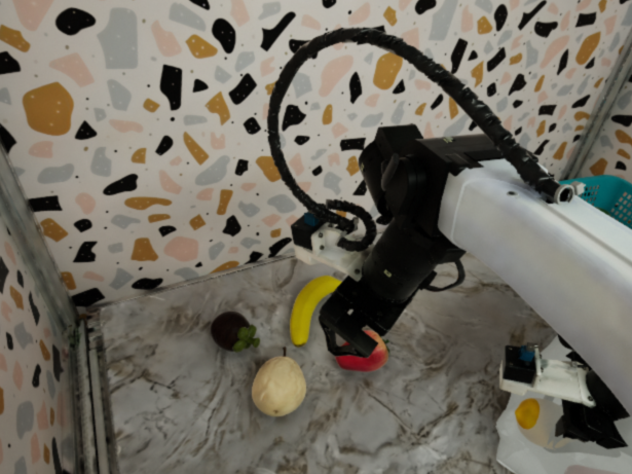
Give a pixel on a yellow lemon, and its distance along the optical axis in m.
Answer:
(531,411), 0.517 m

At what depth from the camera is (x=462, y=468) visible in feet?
1.751

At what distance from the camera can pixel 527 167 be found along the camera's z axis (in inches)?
9.37

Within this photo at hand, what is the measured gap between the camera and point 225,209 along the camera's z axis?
2.389ft

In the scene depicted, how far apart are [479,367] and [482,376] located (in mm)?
16

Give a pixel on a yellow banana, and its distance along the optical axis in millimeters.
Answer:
(300, 327), 658 millimeters

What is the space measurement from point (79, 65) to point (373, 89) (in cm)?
43.7

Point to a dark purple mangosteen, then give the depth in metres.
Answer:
(229, 337), 0.612 metres

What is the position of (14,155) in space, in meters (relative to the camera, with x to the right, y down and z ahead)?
(-0.374, -0.101, 0.532)

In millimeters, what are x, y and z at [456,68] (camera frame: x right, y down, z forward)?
(256, -306, 775)

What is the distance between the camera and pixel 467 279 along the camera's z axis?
79.8 cm

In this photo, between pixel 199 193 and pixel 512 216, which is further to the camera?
pixel 199 193

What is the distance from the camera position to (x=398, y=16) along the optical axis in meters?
0.663

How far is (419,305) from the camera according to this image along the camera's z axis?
74.0cm

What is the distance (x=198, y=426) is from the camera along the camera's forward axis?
1.822ft

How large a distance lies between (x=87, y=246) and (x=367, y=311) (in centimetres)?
46.7

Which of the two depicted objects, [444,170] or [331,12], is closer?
[444,170]

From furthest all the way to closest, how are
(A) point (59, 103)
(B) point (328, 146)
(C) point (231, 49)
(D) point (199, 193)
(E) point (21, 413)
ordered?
(B) point (328, 146) → (D) point (199, 193) → (C) point (231, 49) → (A) point (59, 103) → (E) point (21, 413)

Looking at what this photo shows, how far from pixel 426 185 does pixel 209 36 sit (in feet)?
1.323

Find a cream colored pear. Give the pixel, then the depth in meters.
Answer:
(285, 393), 0.540 meters

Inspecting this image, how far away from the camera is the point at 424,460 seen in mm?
539
